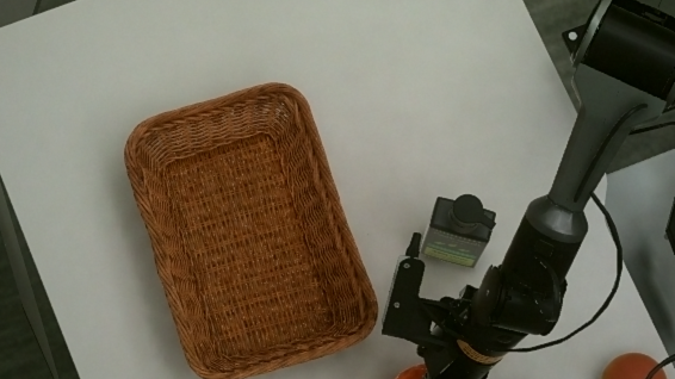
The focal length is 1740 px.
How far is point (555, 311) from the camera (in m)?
1.509
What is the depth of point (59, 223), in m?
1.855
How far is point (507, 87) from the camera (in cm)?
191.7
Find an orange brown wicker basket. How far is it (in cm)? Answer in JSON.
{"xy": [175, 263], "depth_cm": 180.7}
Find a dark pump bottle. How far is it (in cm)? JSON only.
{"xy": [472, 223], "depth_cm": 173.4}
